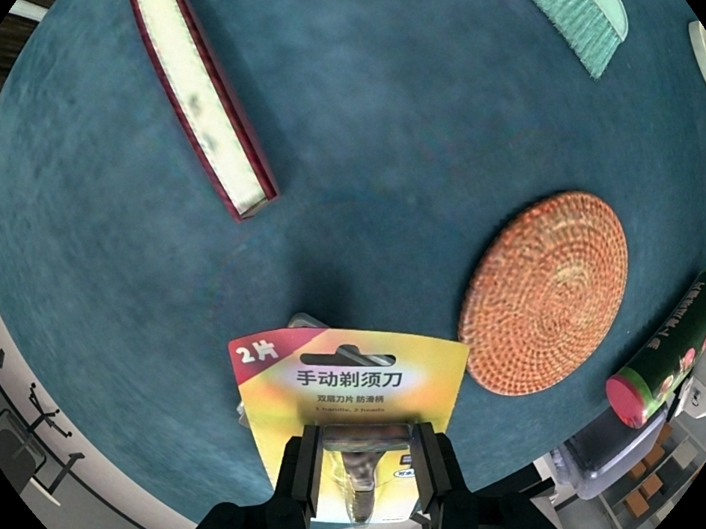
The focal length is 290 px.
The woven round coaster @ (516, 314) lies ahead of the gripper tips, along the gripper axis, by 2.6 inches.
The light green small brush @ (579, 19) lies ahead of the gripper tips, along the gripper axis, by 2.6 inches.
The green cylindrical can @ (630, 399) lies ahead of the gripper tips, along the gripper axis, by 1.2 inches.
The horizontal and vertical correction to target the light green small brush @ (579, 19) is 6.0 inches to the right and 9.2 inches up.
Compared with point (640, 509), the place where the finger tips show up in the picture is higher.
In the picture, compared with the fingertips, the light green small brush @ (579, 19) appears higher.
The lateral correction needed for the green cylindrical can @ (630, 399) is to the right.
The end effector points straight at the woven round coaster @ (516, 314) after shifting 3.9 inches to the right and 1.0 inches up.
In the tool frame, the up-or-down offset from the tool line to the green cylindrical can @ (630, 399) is 2.7 inches down.
